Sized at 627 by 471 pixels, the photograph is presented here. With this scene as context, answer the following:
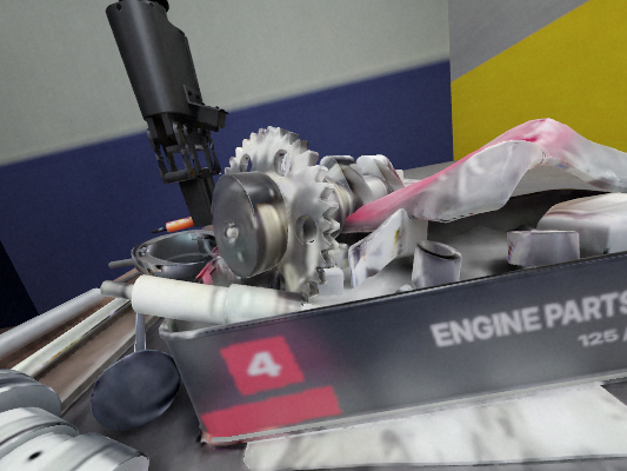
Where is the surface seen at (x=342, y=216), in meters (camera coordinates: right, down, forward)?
(0.012, -0.008, 0.107)

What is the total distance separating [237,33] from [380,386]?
87.9 centimetres

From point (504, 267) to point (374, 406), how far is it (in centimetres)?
6.2

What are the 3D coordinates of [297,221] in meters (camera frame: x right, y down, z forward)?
(-0.006, -0.004, 0.085)

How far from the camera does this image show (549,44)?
0.42 m

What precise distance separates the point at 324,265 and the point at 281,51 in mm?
808

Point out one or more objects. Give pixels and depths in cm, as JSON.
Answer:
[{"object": "camshaft", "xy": [252, 224], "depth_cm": 7.8}, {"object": "white paper", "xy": [539, 433], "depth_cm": 6.8}, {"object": "black engine valve", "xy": [147, 377], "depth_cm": 8.7}]

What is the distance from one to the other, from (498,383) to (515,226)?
0.281 feet

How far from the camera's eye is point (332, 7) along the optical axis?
671mm

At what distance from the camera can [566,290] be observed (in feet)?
0.23

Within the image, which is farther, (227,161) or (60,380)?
(227,161)

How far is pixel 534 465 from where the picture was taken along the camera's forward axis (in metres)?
0.06

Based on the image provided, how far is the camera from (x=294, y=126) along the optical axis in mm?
752

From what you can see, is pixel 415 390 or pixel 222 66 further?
pixel 222 66

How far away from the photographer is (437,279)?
8.8 cm

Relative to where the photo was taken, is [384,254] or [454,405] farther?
[384,254]

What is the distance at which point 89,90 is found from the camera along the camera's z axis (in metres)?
0.73

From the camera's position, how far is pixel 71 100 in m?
0.74
